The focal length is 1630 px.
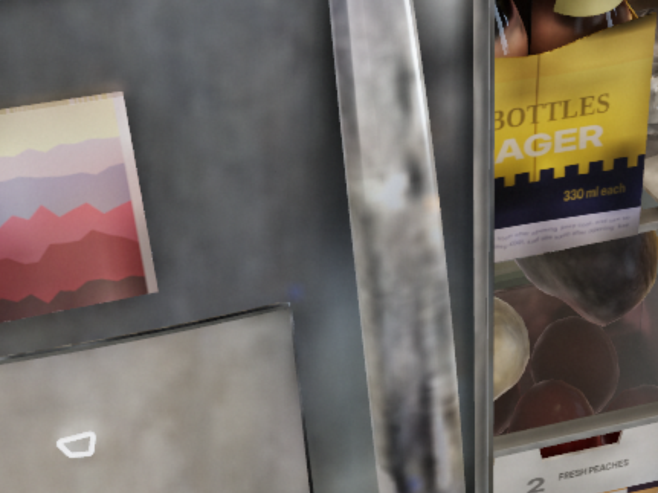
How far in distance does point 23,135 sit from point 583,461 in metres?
0.716

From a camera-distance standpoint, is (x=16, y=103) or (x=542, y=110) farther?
(x=542, y=110)

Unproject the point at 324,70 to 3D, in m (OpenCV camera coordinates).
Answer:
(-0.002, -0.060, 0.561)

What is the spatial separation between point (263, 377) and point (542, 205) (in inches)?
12.61

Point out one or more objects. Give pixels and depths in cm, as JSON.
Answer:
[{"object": "picture magnet", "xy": [78, 225], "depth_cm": 57.2}]

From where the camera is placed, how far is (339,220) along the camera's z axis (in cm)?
60.5

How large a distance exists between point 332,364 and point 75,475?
0.373 feet

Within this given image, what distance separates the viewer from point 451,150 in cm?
60.1

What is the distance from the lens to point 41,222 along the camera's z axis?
0.568 meters

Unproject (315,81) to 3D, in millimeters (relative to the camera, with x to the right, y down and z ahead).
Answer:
(-5, -57, 563)

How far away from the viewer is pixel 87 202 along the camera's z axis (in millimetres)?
567

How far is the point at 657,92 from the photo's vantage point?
0.986 metres

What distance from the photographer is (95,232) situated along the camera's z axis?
576mm

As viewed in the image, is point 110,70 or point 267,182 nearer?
point 110,70

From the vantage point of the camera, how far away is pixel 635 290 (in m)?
1.080

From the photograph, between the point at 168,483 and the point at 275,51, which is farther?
the point at 168,483

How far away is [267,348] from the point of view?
2.079ft

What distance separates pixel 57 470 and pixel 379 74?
222mm
